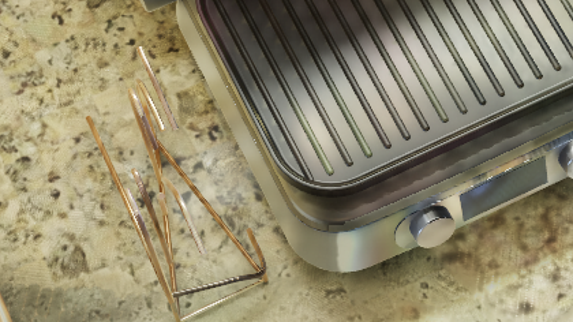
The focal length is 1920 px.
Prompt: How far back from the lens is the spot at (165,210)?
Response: 1.32 m

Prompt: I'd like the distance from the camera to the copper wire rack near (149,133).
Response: 1.29 m

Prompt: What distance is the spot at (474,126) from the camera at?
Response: 1.33 m

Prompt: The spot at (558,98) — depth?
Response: 1.35 m

